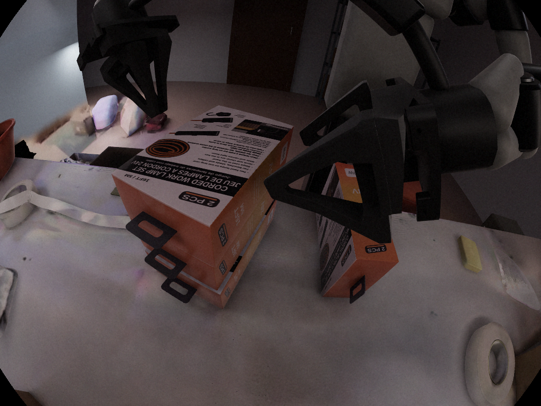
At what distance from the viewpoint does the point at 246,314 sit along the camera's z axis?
0.24 m

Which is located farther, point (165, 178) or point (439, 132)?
point (165, 178)

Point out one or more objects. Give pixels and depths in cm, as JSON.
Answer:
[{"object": "translucent bag", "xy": [505, 263], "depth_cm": 33.8}, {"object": "white tape roll", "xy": [474, 341], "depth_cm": 19.5}]

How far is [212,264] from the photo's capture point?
0.525ft

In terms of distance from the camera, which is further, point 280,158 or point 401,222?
point 401,222

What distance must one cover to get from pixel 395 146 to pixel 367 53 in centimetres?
37.3

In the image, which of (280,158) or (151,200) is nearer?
(151,200)

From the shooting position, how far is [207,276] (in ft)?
0.61

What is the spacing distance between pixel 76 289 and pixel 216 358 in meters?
0.22

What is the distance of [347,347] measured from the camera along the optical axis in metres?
0.22

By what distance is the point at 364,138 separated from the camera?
2.94 inches

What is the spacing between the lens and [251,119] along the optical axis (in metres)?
0.23

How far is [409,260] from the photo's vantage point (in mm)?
325

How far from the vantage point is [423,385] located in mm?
171

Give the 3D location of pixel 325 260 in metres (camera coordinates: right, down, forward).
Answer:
(0.074, 0.078, 0.282)

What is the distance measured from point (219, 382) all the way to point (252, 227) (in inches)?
7.18

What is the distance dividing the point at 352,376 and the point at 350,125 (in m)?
0.27

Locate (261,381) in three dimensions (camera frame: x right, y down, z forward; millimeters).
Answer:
(-9, 195, 182)
